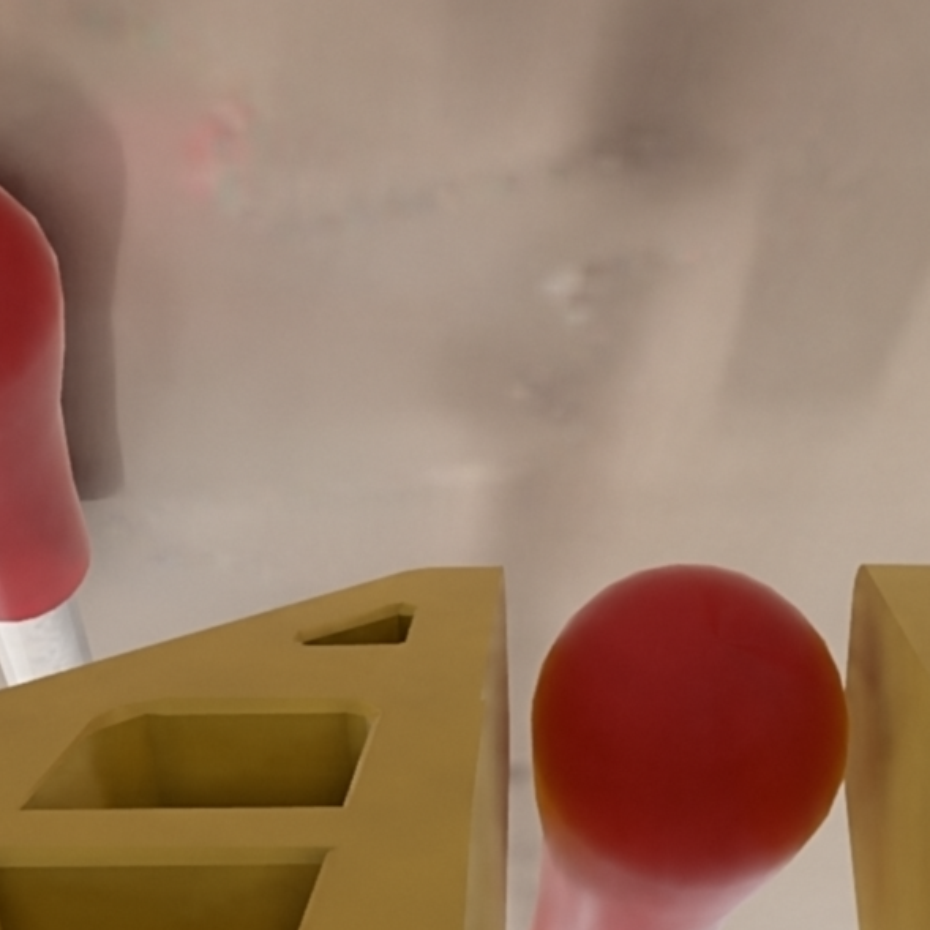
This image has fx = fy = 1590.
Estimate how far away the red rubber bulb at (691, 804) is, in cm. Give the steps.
Real size ≈ 1.4 cm
Opposite edges: (535, 800), (830, 809)
Size in the image = √((830 − 535)² + (809 − 800)²) = 295 px
Depth = focal length × real size / size in the image = 1590 × 1.4 / 295 = 7.5 cm
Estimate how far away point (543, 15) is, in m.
0.087
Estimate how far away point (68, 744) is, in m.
0.058
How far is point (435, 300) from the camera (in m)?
0.105
